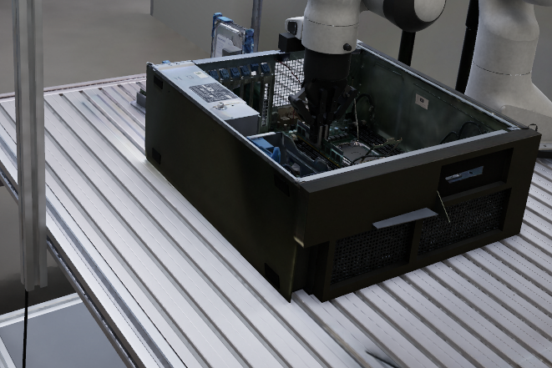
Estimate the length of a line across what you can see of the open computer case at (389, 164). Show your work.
Actual size ≈ 54.6 cm
Edge pixels: (176, 188), (538, 149)
Size in pixels = √((538 − 176)² + (188 − 149)²) = 364 px
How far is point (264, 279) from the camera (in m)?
1.058
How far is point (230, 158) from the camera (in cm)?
109.5
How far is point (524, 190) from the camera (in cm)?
119.5
